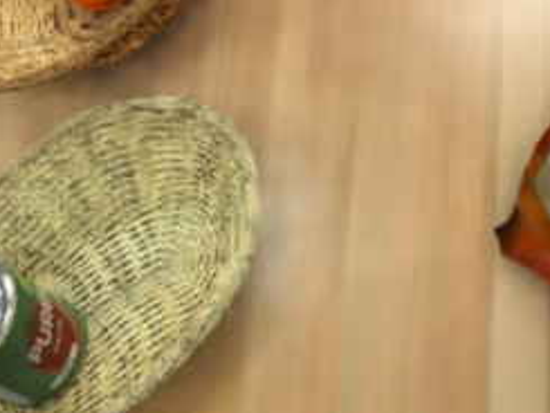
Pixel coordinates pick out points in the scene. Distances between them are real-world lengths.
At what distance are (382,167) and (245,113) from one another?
0.315 feet

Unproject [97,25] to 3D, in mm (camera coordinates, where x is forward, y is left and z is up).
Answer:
(814, 114, 116)

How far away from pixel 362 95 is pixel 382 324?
13.4 centimetres

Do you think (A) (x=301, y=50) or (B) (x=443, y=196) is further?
(A) (x=301, y=50)

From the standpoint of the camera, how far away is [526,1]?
691 mm

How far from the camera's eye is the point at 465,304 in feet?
2.10

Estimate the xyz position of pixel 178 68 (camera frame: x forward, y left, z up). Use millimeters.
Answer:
(773, 59, 84)

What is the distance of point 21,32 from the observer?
0.82m

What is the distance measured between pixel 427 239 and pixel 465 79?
0.09 meters

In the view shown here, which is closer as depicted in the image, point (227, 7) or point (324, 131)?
point (324, 131)

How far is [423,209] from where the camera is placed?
0.67m

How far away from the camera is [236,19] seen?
768 mm

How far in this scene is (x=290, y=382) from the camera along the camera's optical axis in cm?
66.3

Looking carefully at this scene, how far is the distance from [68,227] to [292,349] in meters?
0.16

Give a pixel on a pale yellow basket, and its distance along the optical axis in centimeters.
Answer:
(245, 216), 67.7 centimeters

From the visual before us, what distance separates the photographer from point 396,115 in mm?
697

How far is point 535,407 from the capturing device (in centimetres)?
60.6

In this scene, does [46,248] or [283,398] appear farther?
[46,248]
